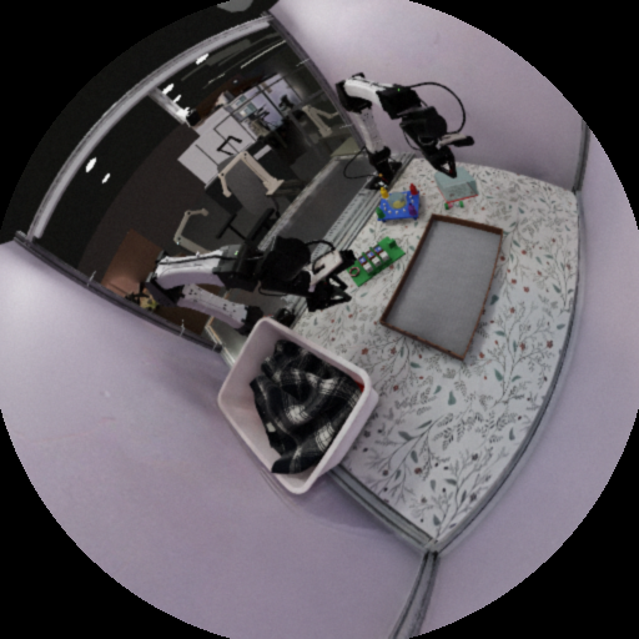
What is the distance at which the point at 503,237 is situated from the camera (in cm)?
46.8

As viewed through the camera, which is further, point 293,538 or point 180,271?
point 180,271

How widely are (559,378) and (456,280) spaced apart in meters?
0.363

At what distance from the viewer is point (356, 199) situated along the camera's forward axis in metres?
0.845

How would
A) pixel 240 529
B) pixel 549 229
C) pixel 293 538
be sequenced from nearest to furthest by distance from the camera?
pixel 240 529 → pixel 293 538 → pixel 549 229

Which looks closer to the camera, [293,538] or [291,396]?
[293,538]

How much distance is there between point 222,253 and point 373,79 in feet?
3.037

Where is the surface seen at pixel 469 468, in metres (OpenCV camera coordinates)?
(0.313, 0.310, 0.331)

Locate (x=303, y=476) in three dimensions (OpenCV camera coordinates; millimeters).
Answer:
(-32, 325, 397)

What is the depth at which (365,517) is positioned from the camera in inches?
15.62

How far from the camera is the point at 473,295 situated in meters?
0.469

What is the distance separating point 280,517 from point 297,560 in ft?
0.311

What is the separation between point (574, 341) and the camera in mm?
283

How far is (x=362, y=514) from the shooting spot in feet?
1.325

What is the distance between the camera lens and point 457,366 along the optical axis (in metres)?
0.439

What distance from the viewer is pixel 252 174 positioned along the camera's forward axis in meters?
1.243

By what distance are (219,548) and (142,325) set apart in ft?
2.243
